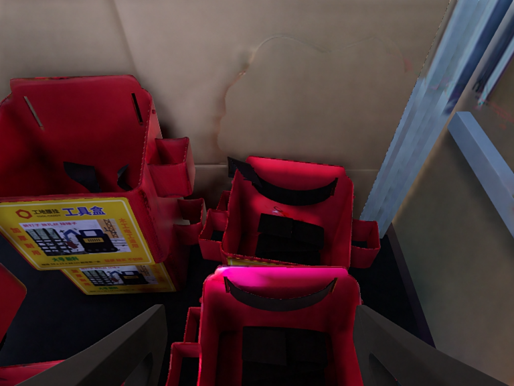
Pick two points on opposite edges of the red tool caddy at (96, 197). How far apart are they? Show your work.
Actual size: about 19.9 cm
Edges: (93, 75), (99, 267)
Size in pixels = sqrt((99 - 93)^2 + (267 - 75)^2) = 192 px
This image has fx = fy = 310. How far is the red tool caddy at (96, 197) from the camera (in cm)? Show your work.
Depth = focal length * actual size / size in pixels = 310 * 19.9 / 192 = 32.1 cm
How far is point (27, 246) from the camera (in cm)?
31.0
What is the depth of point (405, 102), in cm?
33.8
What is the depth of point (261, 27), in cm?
28.3
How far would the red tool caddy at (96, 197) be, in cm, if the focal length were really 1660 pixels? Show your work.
Depth = focal length * actual size / size in pixels = 1660 * 19.9 / 192 = 172.1 cm
